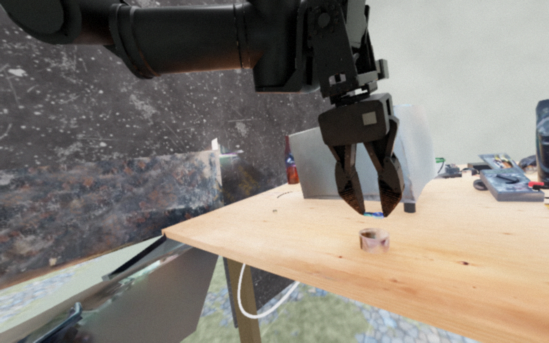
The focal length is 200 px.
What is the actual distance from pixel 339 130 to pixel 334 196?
13.01 inches

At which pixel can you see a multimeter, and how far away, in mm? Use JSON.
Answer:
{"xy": [515, 184], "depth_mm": 422}

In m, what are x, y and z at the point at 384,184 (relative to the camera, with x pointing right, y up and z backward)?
(0.147, -0.017, -0.267)

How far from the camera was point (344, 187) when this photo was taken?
0.31 meters

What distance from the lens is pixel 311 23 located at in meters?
0.21

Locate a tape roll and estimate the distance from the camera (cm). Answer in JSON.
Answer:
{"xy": [369, 244], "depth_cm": 28.9}

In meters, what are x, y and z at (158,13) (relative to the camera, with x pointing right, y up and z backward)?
(-0.137, 0.186, -0.236)

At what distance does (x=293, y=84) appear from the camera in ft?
0.84

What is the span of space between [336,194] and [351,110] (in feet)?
1.13

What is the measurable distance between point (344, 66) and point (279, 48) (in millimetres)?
92

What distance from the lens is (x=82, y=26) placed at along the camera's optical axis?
0.735 feet

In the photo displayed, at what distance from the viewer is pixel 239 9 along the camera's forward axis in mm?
242

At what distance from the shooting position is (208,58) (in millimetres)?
259

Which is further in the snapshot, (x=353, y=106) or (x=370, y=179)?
(x=370, y=179)

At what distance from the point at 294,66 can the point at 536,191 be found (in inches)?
20.67

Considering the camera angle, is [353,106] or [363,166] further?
[363,166]

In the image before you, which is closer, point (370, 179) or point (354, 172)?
point (354, 172)

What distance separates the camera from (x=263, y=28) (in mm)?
244

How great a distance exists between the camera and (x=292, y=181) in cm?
95.5
